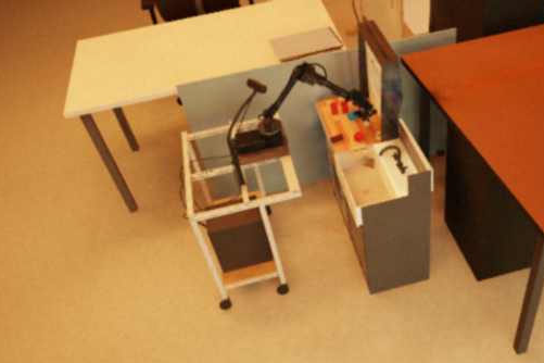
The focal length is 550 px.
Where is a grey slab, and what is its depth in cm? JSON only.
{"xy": [286, 47], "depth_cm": 260.1}
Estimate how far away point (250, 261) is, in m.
2.368
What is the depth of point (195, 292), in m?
2.545
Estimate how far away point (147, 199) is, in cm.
303.5
